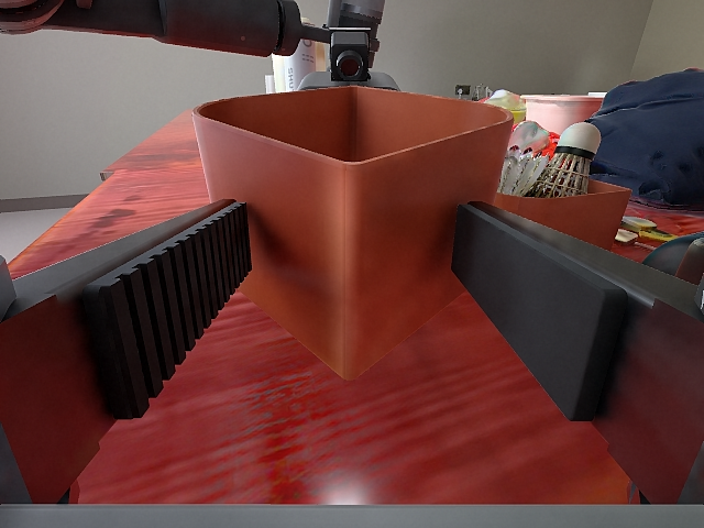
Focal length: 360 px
**Question:** Based on this photo, what's the distance between the surface at (249, 400) and the orange-brown container @ (322, 182)?
**Answer:** 12.6 cm

**Question:** Where along the depth axis is the shuttlecock @ (581, 140), counting from the camera?
**Answer:** 25.3 cm

**Question:** Length of the straight line joining the surface at (252, 196) and the shuttlecock @ (581, 140)?
**Answer:** 25.4 cm

**Question:** Does the surface at (641, 134) lie farther from the camera than the orange-brown container @ (322, 182)?
**Answer:** yes

**Question:** Where along the depth axis is the surface at (249, 400), counting from the camera?
**Answer:** 16.3 cm

**Question:** Next: depth of the surface at (50, 252) minus depth of the surface at (57, 440).
**Answer:** 26.5 cm

**Question:** Distance between the surface at (524, 279) and the surface at (641, 134) please
**Answer:** 57.0 cm

